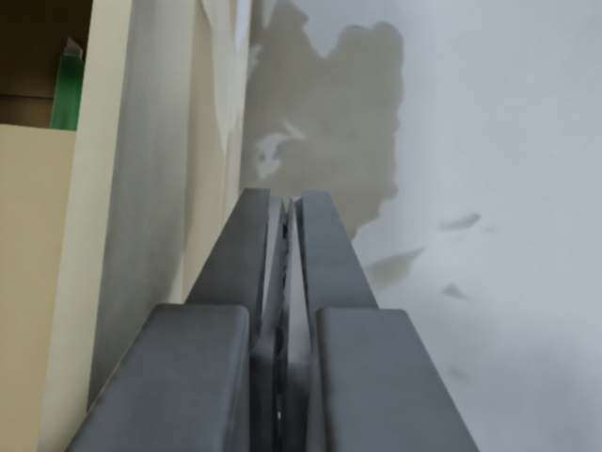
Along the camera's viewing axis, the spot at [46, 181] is 149 millimetres out.
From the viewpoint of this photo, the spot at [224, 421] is 23 millimetres away.
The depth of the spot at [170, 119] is 55 millimetres.
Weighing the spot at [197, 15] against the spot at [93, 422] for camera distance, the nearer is the spot at [93, 422].
